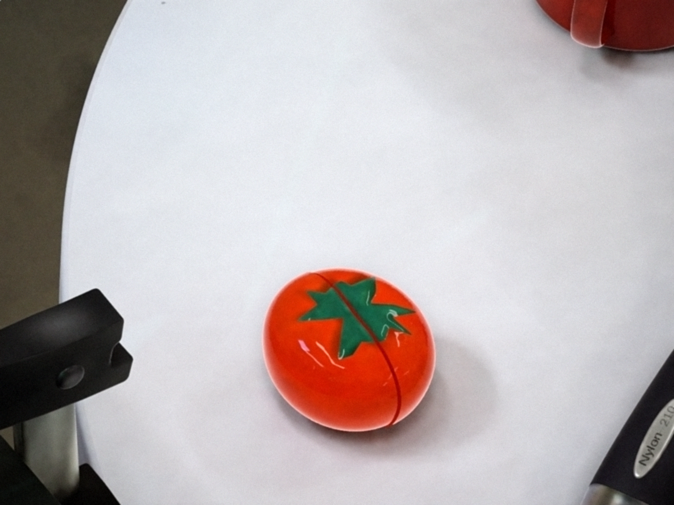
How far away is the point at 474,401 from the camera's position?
0.94 meters

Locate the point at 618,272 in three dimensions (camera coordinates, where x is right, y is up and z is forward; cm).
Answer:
(10.6, -0.8, 99.8)

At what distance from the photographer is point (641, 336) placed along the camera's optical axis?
3.200ft

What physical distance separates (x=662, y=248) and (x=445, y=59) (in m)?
0.13

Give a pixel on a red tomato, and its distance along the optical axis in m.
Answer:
[357,366], 0.896 m

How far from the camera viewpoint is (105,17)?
7.236ft

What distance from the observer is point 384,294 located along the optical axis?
91.7 cm

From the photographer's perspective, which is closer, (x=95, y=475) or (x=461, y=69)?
(x=95, y=475)

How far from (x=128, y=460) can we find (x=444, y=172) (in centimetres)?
19.4

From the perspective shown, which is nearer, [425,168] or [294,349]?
[294,349]

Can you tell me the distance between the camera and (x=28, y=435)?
2.488 feet

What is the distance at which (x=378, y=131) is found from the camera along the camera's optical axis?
1.04 metres

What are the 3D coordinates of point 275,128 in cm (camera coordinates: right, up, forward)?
(-2.4, 4.9, 103.6)

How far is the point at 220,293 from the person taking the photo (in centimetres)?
96.9

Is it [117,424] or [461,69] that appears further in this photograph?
[461,69]

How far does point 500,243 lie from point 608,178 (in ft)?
0.20

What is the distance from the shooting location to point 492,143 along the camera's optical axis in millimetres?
1043

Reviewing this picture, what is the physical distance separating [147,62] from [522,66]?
0.15 metres
